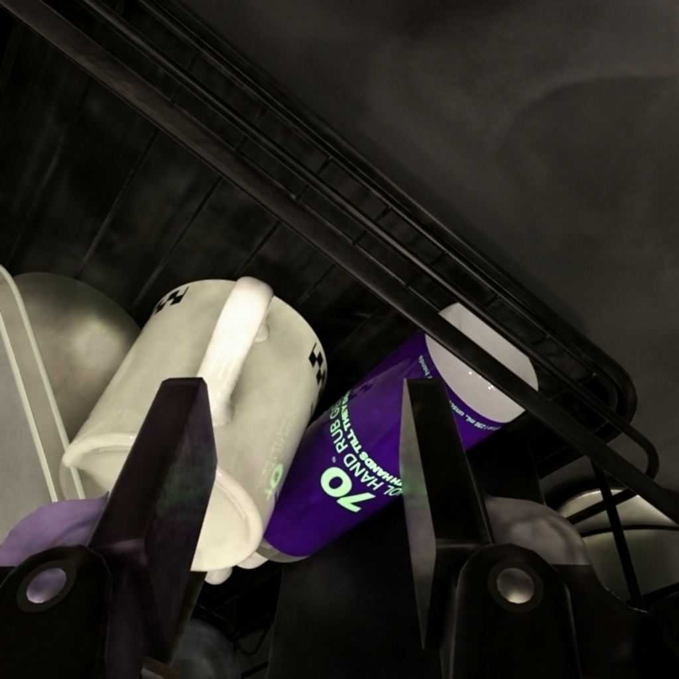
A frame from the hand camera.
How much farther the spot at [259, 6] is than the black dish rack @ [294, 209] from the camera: 0.086 metres.
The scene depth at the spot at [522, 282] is 0.280 metres.
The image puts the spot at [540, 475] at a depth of 0.292 metres.
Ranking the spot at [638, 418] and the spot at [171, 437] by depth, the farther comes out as the spot at [638, 418].
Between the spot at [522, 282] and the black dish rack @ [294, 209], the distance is 0.166 metres.
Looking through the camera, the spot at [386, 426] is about 0.222 metres away.
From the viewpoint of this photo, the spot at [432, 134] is 0.246 metres away.
